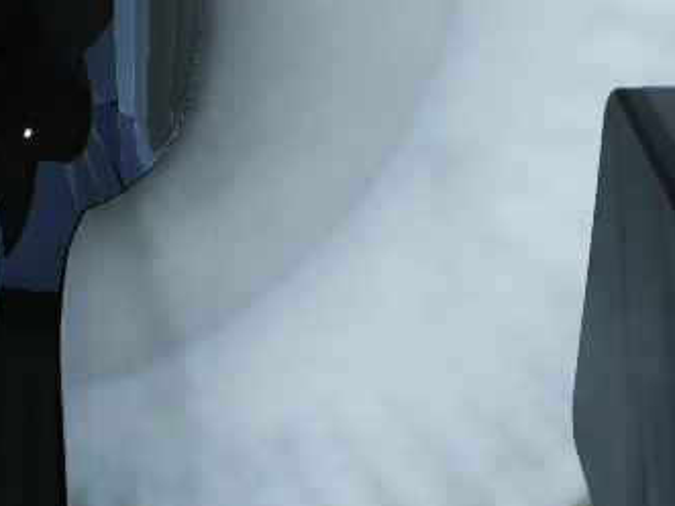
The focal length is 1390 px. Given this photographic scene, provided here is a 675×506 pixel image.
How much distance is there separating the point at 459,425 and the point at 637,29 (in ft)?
0.17

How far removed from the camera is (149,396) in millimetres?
183

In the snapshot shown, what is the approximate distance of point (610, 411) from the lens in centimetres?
7.0

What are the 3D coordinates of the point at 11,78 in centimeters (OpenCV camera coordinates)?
(-3.8, -2.0, 16.0)

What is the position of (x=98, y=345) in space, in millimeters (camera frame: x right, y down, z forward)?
(-31, 12, 181)

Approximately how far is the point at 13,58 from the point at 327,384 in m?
0.06

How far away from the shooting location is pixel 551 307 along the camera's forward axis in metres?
0.16

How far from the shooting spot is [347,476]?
0.18 meters

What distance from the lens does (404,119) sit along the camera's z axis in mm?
167

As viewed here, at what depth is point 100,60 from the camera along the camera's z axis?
15.9 centimetres

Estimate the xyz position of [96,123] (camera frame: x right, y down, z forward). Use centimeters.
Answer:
(-2.8, -1.5, 16.1)

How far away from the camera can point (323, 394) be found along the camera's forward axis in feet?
0.58

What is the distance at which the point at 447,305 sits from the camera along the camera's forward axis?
0.557 ft

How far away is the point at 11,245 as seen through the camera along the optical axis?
160 millimetres
